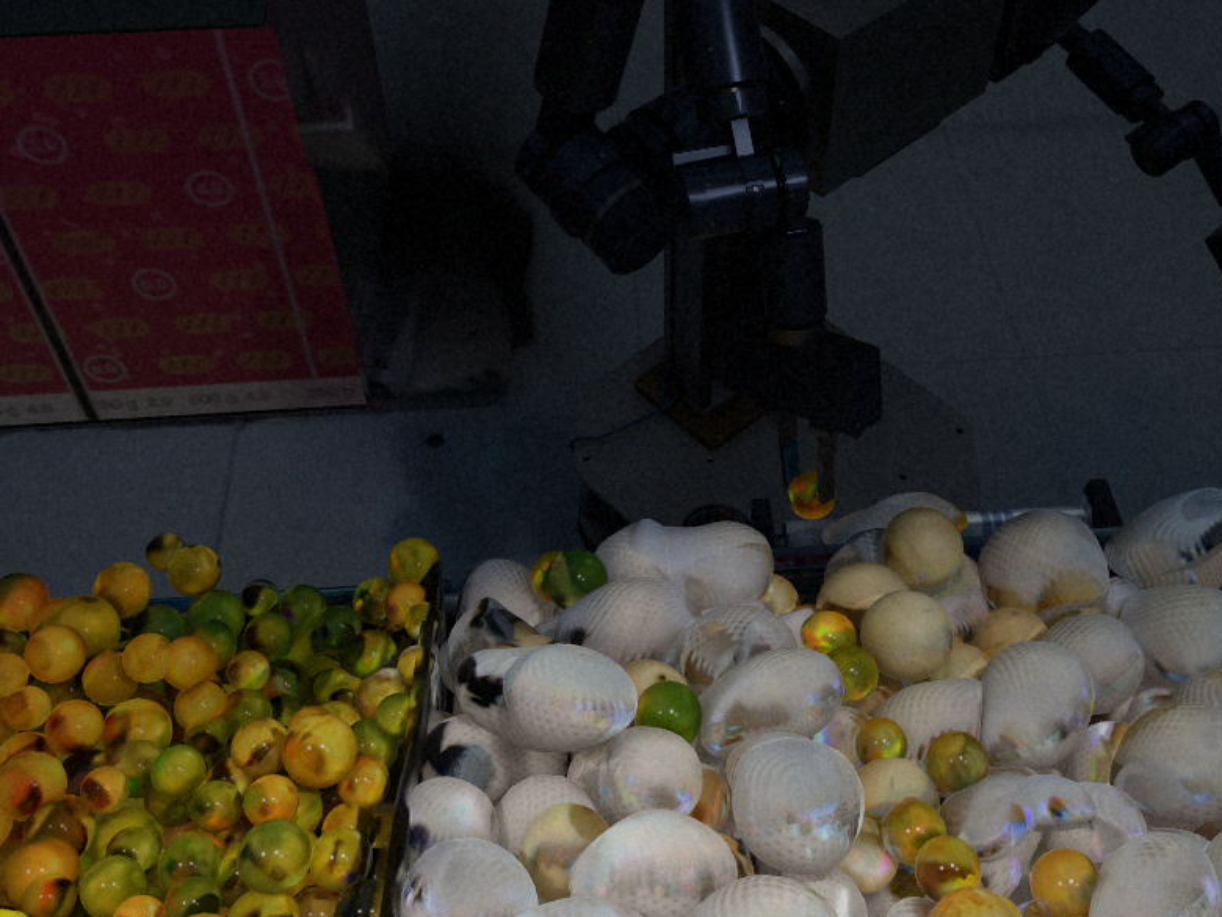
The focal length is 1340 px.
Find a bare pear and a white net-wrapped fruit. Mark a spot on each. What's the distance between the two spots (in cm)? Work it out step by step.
Bare pear: at (903, 634), depth ≈ 119.5 cm
White net-wrapped fruit: at (571, 710), depth ≈ 100.8 cm
Difference across the image ≈ 28.2 cm
Depth difference = 119.5 − 100.8 = 18.7 cm
Total distance = √(difference across the image² + depth difference²) = √(28.2² + 18.7²) = 33.8 cm
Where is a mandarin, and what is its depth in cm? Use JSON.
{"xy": [329, 745], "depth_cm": 108.1}
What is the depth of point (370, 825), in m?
1.08
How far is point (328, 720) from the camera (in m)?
1.10
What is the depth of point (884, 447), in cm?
212.2
